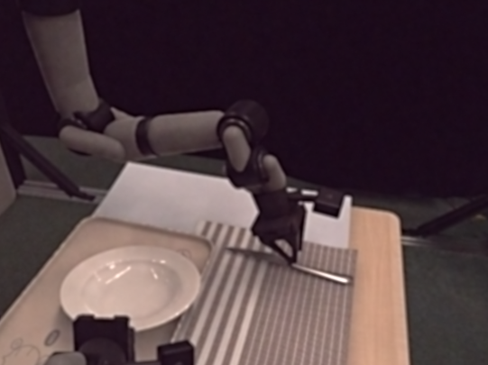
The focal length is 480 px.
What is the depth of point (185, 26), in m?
1.915
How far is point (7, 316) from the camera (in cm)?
73.0
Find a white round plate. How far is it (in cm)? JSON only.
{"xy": [100, 287], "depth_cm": 76.2}
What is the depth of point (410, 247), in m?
1.837
